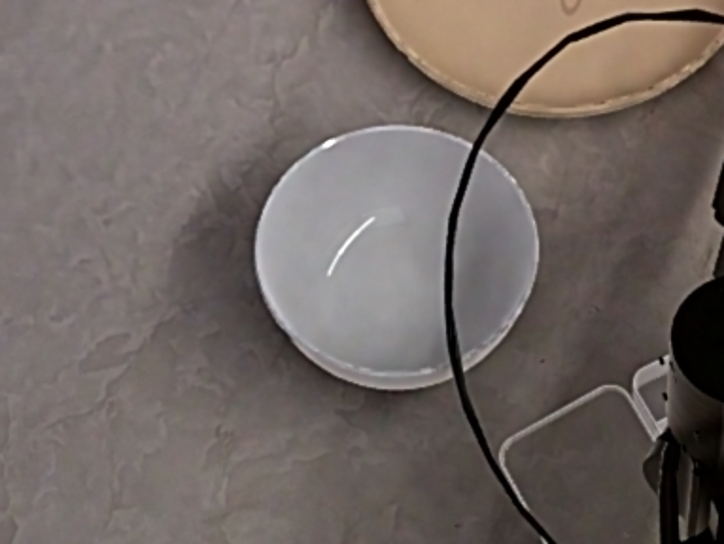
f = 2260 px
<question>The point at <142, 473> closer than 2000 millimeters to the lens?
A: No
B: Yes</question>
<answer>B</answer>
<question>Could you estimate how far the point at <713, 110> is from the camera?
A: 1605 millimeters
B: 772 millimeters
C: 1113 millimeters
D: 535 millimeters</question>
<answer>C</answer>
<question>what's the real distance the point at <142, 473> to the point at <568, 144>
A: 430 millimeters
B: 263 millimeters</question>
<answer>B</answer>
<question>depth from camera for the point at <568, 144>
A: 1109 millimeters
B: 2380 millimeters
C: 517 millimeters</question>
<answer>A</answer>
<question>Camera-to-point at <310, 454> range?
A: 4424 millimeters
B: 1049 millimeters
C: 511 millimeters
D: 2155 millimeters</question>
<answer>B</answer>
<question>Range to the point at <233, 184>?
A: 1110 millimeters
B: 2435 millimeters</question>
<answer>A</answer>
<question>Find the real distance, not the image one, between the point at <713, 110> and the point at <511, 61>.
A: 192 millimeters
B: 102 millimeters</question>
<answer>B</answer>
